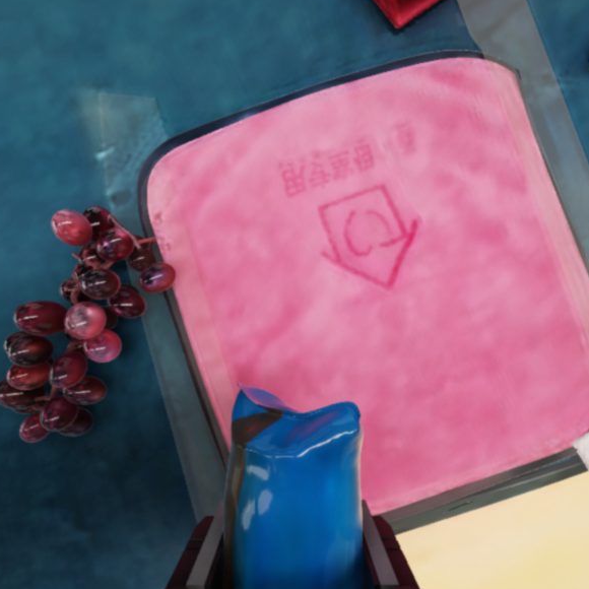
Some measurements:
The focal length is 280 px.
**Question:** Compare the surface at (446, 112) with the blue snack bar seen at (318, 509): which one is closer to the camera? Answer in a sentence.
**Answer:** The closer one is the blue snack bar seen at (318, 509).

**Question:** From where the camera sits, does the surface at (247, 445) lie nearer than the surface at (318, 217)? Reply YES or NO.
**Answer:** YES

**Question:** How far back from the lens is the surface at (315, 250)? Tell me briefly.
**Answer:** That's 194 mm.

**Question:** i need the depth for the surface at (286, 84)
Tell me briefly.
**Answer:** Estimated at 210 mm.

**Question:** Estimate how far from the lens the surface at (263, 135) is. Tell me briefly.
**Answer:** Around 197 mm.

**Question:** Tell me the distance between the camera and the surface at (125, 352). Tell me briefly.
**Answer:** It's roughly 197 mm from the lens.

